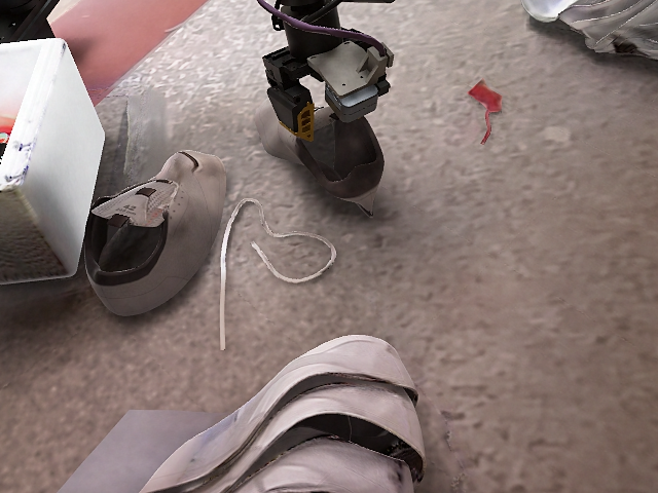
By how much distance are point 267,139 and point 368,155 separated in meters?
0.148

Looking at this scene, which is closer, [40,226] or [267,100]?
[40,226]

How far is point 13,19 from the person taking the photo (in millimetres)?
875

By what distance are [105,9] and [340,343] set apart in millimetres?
842

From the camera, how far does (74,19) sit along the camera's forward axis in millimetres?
1075

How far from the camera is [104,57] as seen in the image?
99.7 centimetres

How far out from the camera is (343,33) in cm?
52.8

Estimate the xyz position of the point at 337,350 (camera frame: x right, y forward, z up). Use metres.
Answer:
(0.007, 0.524, -0.087)

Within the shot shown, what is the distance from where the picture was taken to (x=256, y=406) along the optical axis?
1.683ft

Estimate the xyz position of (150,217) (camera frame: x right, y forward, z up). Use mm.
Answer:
(-185, 649, 30)

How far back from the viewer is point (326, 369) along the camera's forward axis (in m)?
0.496

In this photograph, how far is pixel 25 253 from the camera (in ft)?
2.220

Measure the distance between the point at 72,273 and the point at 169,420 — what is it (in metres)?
0.230

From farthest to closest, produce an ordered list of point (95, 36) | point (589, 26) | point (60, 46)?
point (95, 36), point (589, 26), point (60, 46)

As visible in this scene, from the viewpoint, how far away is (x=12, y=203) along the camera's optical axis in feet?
2.016

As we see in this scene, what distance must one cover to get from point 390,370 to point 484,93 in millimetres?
490
